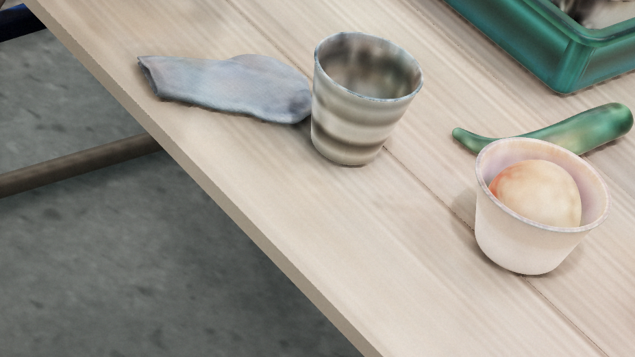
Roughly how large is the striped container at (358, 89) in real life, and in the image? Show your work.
Real size: about 9.3 cm
Edges: (363, 163), (371, 34)
Size in pixels = sqrt((371 - 363)^2 + (163 - 34)^2) = 129 px
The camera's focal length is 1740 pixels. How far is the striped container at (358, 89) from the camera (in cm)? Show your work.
Distance = focal length * real size / size in pixels = 1740 * 9.3 / 129 = 125.4 cm
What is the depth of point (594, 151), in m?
1.34
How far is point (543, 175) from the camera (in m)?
1.18
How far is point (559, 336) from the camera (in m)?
1.16
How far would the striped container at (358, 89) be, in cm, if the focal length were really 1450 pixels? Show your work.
Distance = focal length * real size / size in pixels = 1450 * 9.3 / 129 = 104.5 cm
